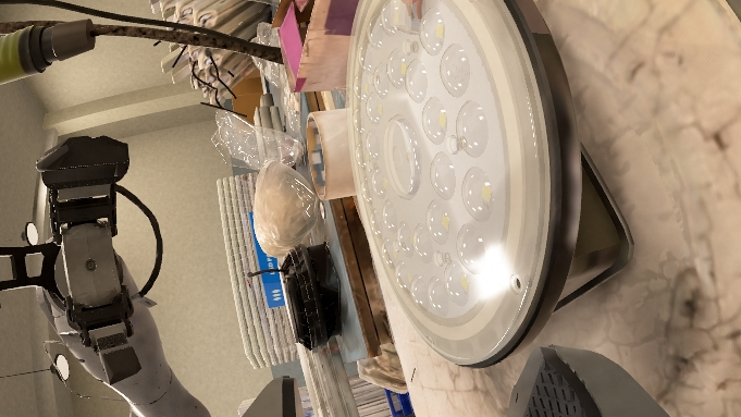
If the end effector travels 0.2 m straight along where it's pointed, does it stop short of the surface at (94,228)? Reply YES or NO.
NO.
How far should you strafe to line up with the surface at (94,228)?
0.211 m left.
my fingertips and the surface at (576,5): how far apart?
0.145 m.
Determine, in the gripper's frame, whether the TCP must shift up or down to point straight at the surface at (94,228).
Down.
